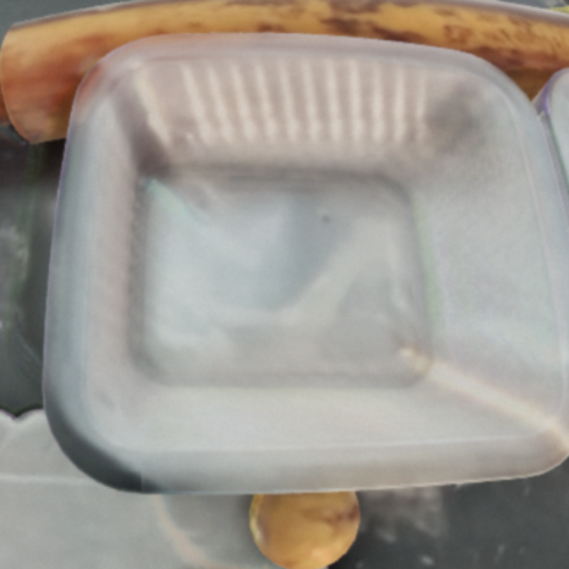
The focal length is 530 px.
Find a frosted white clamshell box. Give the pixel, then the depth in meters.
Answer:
[369,186], 0.208 meters

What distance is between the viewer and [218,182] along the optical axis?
20.3 centimetres

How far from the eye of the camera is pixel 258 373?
18.2 cm

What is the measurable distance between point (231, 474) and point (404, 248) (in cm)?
11.5

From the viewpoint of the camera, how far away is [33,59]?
0.177 m

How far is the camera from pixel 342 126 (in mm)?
189

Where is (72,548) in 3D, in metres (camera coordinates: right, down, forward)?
(-0.080, 0.098, 0.170)

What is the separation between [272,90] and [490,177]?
0.080 meters

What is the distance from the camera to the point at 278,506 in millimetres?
170

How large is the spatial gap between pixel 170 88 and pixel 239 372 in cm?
10.2

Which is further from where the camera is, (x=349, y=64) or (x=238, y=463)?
(x=349, y=64)

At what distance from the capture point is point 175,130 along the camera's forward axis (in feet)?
0.616

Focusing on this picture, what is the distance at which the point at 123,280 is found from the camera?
0.574 ft

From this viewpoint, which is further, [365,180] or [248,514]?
[365,180]

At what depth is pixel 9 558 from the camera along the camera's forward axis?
0.166 metres

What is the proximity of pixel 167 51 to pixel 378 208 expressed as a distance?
9.8cm

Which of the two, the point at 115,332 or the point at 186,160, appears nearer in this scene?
the point at 115,332

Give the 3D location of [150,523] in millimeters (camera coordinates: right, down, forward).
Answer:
(-50, 88, 176)
